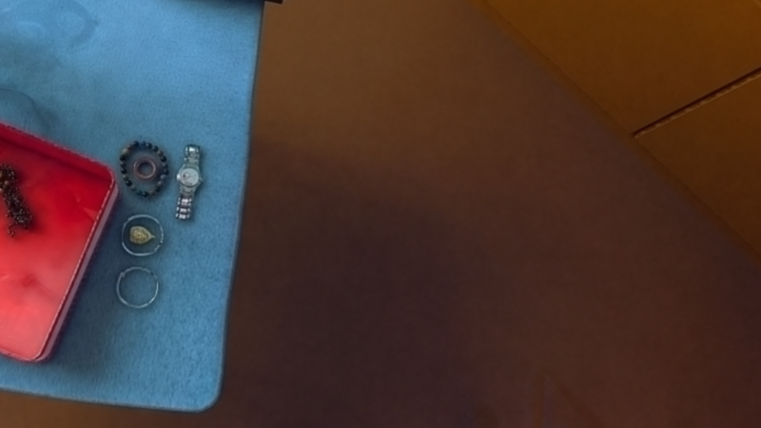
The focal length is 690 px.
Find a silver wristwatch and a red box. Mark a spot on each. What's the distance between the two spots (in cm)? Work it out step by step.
Silver wristwatch: at (192, 175), depth ~ 86.0 cm
Red box: at (47, 267), depth ~ 81.8 cm
Offset across the image ~ 20.0 cm
Depth offset = 86.0 - 81.8 = 4.2 cm
Distance = sqrt(offset across the image**2 + depth offset**2) = sqrt(20.0**2 + 4.2**2) = 20.4 cm
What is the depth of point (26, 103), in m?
0.834
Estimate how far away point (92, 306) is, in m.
0.827
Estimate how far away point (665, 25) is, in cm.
123.4
